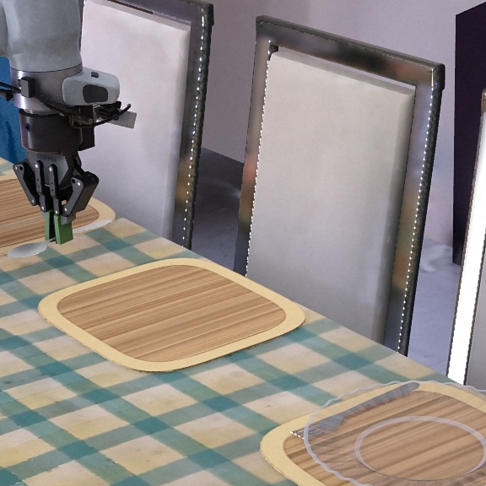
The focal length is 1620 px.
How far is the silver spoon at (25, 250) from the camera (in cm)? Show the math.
Real size ≈ 5.2 cm
Edge pixels: (7, 255), (47, 245)
Size in the image = √((47 − 7)² + (255 − 245)²) = 41 px
Distance = focal length × real size ÷ size in the image = 1620 × 5.2 ÷ 41 = 205.5 cm
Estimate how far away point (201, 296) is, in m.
1.94
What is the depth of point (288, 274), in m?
2.05
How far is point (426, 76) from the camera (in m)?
1.84
